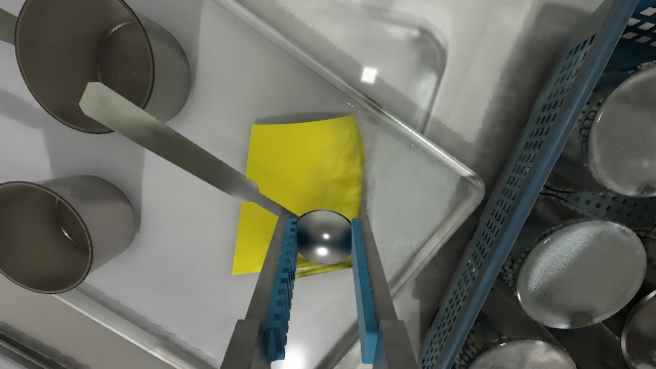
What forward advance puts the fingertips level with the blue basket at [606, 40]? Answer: 2.0 inches
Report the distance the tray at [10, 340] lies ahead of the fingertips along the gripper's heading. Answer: 2.9 inches
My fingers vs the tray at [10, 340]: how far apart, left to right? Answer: 13.2 inches left
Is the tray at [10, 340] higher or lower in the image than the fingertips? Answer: lower
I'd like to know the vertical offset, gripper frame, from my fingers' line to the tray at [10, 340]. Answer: 8.3 inches down
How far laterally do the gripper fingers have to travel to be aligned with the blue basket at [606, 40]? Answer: 5.1 inches right
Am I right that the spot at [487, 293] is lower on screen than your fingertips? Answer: yes
